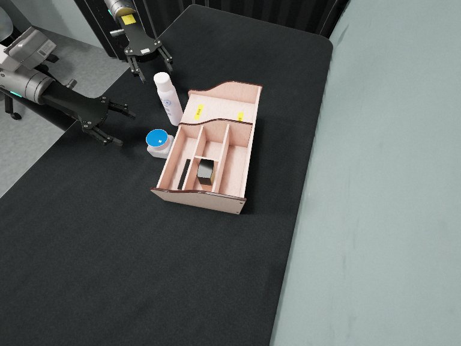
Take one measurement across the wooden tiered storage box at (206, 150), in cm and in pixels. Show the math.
Actual span ≈ 30.0 cm
Endpoints: (196, 206), (219, 83)
Span in the image = √((219 - 196)² + (206 - 83)²) = 125 px
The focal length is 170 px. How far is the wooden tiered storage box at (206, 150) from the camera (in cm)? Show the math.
Depth = focal length × actual span / span in the image = 170 × 30.0 / 125 = 40.8 cm
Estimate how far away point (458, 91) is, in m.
0.155
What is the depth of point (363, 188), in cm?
23.4
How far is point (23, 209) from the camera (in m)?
0.398
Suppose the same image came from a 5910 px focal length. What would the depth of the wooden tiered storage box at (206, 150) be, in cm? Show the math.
Depth = focal length × actual span / span in the image = 5910 × 30.0 / 125 = 1418.4 cm
